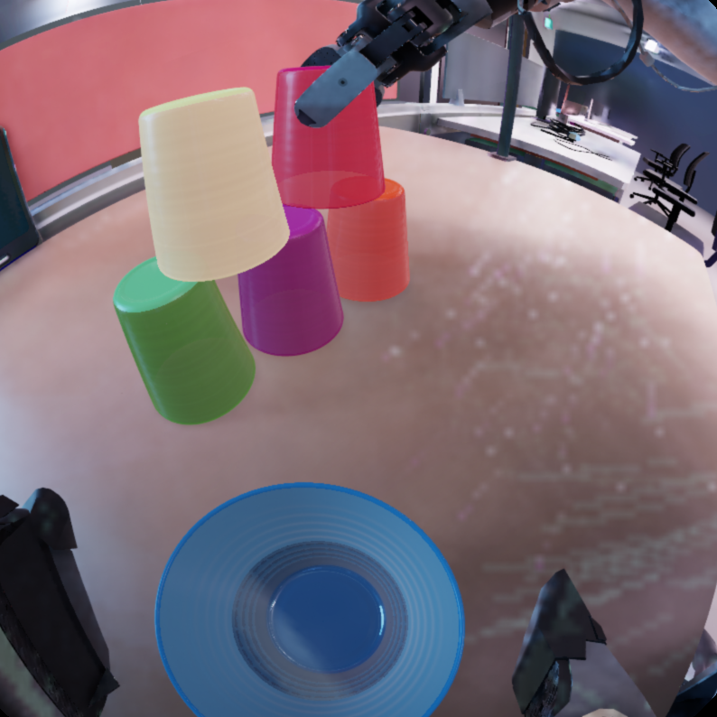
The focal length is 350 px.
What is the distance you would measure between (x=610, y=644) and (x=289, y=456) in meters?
0.210

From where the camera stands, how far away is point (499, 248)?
341 mm

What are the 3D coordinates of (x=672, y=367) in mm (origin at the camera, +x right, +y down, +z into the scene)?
(291, 11, 227)

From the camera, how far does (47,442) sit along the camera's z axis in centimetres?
17.1

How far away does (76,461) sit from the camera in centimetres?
16.6

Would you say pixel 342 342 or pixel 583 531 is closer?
pixel 583 531

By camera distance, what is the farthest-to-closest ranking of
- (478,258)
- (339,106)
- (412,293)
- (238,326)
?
(478,258), (412,293), (238,326), (339,106)

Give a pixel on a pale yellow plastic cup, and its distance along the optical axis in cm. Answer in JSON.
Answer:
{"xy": [222, 159], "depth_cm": 11.9}

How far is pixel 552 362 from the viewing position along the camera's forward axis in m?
0.231

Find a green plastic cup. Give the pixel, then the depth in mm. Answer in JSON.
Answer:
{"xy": [216, 365], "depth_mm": 178}

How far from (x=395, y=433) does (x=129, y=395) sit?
183mm

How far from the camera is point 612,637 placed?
0.102m

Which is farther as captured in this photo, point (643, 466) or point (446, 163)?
point (446, 163)

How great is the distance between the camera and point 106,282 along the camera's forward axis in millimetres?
302

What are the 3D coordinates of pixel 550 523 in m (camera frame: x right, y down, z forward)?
(0.104, 0.089, 0.152)

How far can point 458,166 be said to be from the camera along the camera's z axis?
0.557 metres

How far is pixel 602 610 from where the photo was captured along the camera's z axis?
0.374 feet

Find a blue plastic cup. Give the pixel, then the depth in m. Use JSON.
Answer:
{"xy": [283, 570], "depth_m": 0.107}

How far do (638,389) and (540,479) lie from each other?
0.440 feet

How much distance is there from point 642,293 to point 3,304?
817 millimetres
